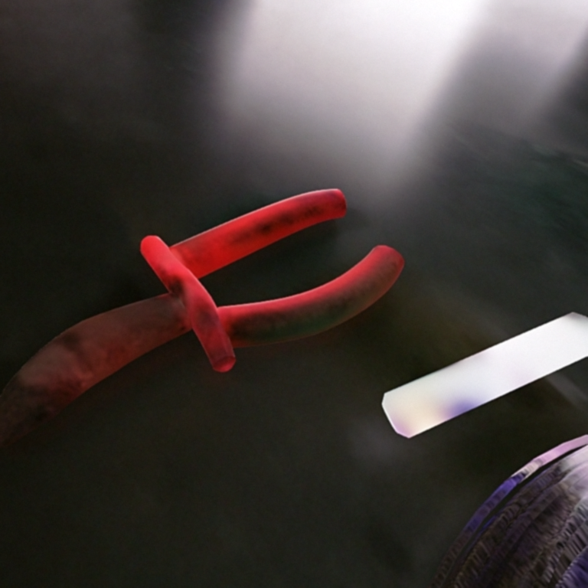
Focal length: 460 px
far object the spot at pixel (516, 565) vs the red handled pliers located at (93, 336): The red handled pliers located at (93, 336).
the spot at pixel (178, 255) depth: 0.221 m.
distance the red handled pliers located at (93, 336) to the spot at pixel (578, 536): 0.195 m.
